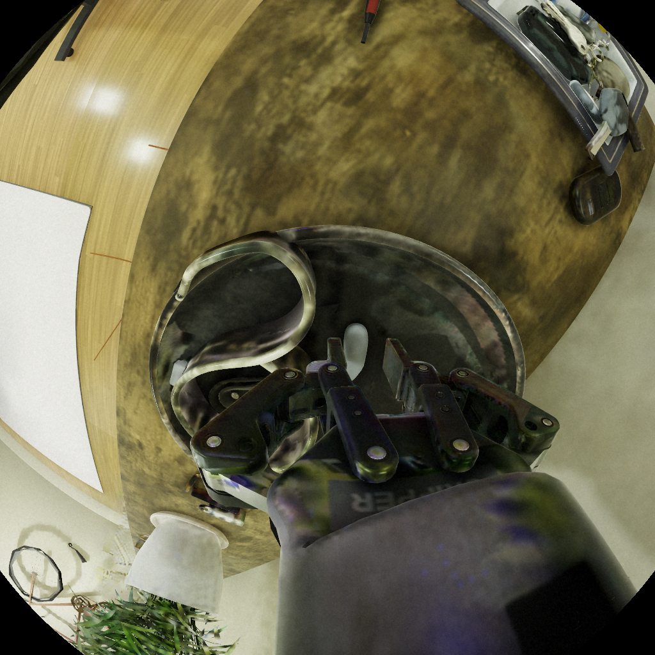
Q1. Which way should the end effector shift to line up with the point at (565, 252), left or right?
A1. right

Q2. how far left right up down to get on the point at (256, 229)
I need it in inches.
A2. 2.5 inches to the left; 2.9 inches up

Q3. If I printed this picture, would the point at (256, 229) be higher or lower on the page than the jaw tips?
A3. higher

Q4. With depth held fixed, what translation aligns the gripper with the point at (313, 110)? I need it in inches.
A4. 1.1 inches to the left; 5.7 inches up

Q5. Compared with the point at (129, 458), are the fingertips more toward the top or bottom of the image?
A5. top

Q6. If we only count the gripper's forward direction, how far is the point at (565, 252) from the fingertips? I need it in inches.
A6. approx. 0.5 inches

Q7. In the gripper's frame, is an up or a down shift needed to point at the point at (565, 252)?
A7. up

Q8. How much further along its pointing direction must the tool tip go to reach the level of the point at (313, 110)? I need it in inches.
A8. approx. 0.4 inches

